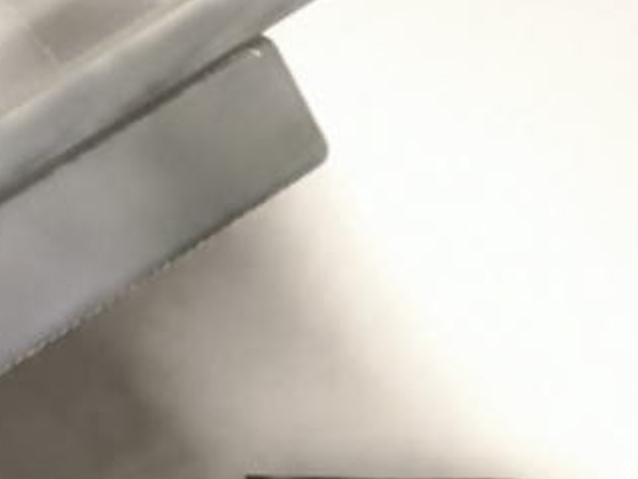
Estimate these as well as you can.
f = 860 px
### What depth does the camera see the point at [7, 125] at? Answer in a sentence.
I'd estimate 3.6 centimeters.

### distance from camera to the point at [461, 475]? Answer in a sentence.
It's 11.9 centimeters away.

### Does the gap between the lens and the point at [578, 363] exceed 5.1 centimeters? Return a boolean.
True

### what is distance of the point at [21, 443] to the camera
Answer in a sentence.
It's about 12.6 centimeters away.

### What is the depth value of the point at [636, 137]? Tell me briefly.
About 13.2 centimeters.

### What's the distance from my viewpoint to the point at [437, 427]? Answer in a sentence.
The camera is 12.1 centimeters from the point at [437, 427].

